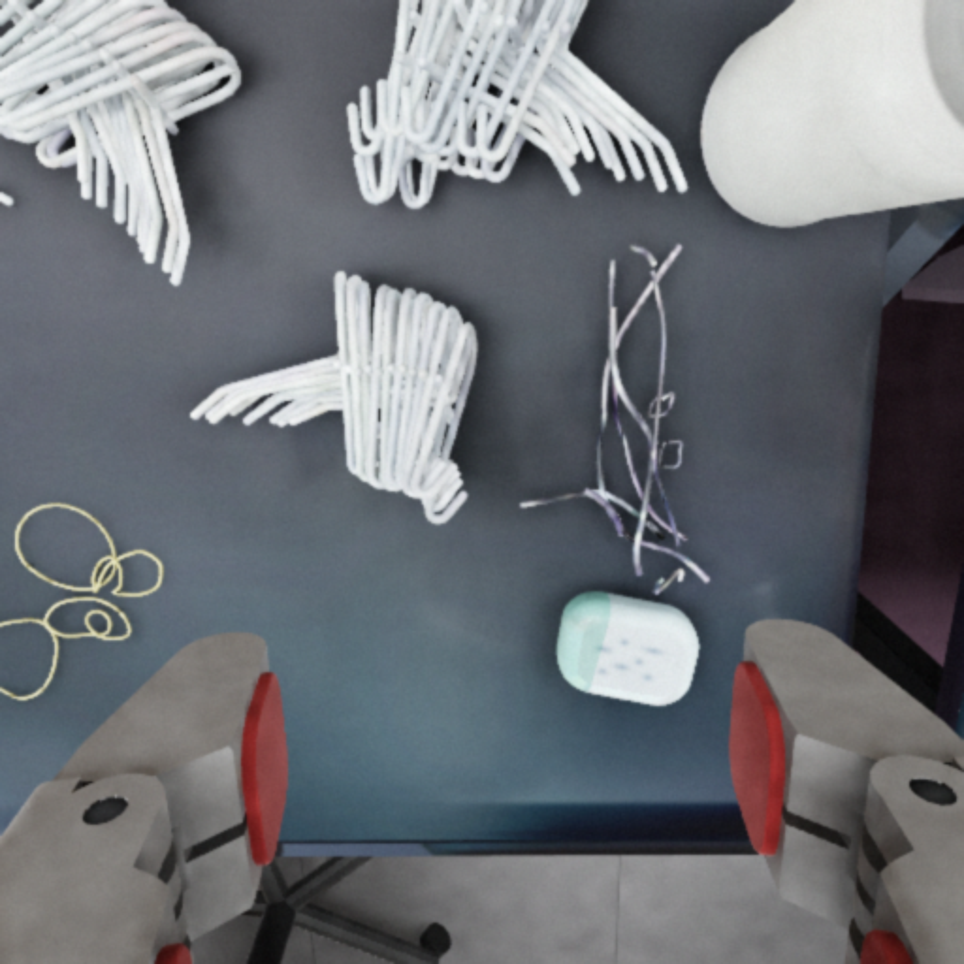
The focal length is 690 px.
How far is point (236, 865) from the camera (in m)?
0.122
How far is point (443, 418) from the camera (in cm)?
26.8
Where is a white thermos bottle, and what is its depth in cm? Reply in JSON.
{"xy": [838, 89], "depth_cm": 15.5}
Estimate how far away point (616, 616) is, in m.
0.291
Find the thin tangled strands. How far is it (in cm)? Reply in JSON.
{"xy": [603, 494], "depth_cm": 29.1}
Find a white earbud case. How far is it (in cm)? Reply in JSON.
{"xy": [594, 654], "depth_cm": 29.5}
